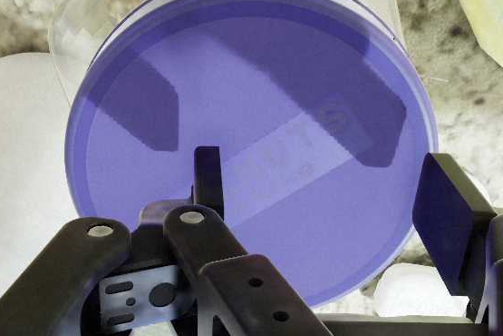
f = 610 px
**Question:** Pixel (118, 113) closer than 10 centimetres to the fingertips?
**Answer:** Yes

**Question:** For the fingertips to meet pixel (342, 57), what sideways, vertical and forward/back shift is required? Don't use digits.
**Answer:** One centimetre right; three centimetres up; one centimetre forward

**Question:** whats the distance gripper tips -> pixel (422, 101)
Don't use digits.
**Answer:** Four centimetres

